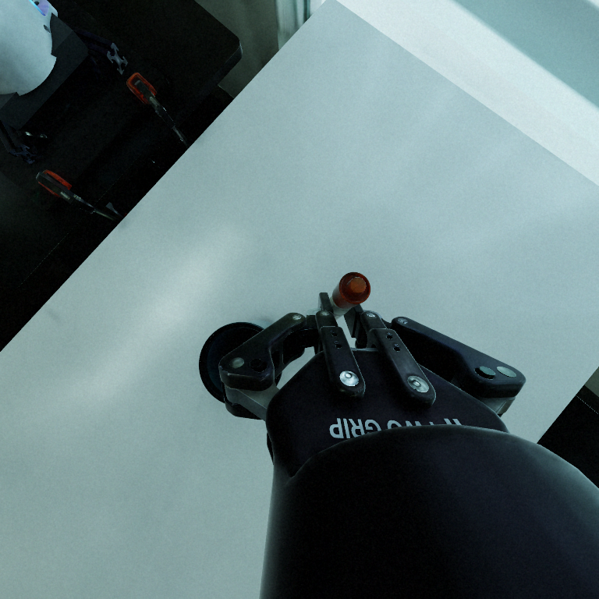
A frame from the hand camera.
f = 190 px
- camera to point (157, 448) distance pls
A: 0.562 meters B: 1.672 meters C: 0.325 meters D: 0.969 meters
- C
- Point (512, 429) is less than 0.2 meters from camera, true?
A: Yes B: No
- B
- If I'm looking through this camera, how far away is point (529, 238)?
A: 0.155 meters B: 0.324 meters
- B
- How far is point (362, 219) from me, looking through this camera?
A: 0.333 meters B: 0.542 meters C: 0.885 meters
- A
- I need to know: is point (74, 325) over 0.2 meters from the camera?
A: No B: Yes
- B
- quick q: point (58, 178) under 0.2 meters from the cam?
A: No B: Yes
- A
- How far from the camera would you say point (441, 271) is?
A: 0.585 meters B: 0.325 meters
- B
